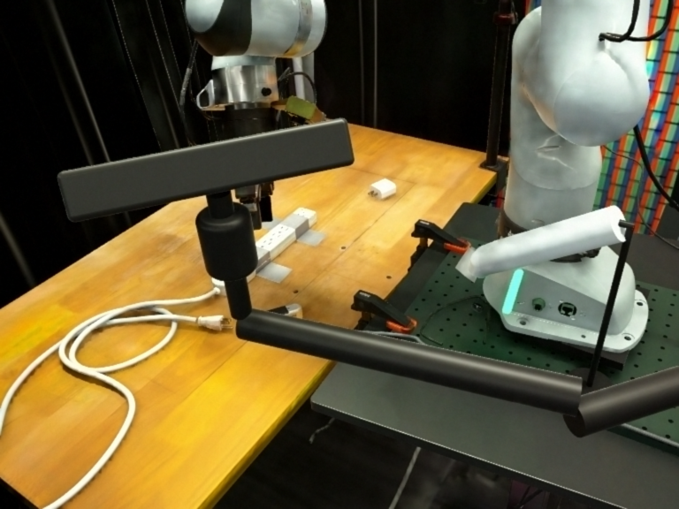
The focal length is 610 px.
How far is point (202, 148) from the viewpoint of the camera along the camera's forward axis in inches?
14.31

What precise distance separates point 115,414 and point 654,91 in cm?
130.3

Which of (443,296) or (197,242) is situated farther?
(197,242)

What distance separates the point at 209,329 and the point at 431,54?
913 millimetres

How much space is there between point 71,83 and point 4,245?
324mm

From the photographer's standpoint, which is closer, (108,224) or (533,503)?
(533,503)

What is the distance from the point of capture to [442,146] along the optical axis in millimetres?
1561

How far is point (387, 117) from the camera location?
165.5 cm

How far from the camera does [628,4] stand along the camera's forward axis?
23.44 inches

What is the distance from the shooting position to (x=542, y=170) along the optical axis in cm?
73.5

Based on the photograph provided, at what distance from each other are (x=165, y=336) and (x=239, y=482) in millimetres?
783

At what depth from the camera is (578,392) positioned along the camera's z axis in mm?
364

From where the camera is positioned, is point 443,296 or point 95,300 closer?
point 443,296

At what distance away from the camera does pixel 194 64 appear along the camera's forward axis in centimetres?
140.6

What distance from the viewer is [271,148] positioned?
1.217 feet

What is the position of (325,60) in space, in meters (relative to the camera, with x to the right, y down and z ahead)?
(-0.037, -0.525, 1.652)

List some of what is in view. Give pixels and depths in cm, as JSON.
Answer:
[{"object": "stand", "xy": [594, 382], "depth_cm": 78.1}, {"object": "white power strip", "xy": [280, 239], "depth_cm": 120.6}, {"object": "duct tape", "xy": [299, 228], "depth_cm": 124.2}]

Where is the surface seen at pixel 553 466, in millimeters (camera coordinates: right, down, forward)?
(246, 244, 704)
